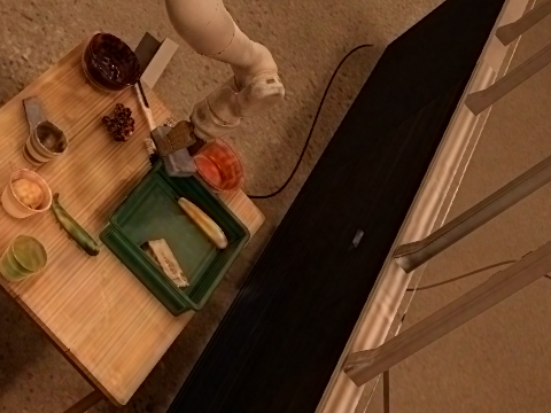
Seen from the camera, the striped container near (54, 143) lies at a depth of 9.1 ft.
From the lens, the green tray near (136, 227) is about 9.4 ft away.
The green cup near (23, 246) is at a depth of 8.4 ft.
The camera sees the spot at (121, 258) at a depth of 9.1 ft.
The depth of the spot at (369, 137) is 13.4 ft.
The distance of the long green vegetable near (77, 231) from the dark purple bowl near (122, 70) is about 1.7 ft.
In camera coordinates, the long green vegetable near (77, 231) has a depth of 8.9 ft.
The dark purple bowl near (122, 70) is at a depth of 10.2 ft.
